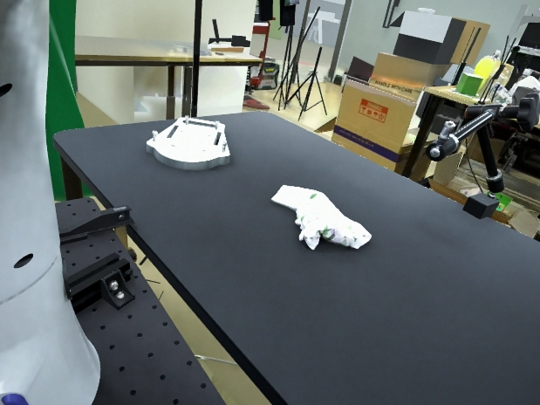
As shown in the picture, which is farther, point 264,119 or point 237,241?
point 264,119

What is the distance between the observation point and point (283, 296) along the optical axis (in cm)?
50.2

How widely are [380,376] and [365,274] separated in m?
0.18

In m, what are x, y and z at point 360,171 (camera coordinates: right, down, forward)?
(0.236, -0.081, 0.934)

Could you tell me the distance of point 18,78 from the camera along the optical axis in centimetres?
14.6

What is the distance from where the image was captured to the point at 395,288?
55.7 cm

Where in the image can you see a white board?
(199, 135)

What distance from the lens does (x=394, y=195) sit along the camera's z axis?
84.6 cm

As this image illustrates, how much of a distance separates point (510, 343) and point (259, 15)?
59.7cm

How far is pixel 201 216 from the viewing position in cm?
63.7

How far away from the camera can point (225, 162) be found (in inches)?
32.68

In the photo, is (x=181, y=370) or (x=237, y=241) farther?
(x=237, y=241)

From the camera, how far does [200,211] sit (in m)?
0.65

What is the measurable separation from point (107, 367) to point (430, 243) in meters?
0.57

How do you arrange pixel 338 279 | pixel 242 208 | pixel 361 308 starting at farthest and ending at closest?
pixel 242 208 → pixel 338 279 → pixel 361 308

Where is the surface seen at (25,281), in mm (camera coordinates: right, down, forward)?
(-143, 46, 211)

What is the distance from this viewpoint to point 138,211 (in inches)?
24.25

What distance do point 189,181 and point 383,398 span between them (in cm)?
51.7

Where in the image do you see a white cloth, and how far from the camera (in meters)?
[312,202], 0.683 meters
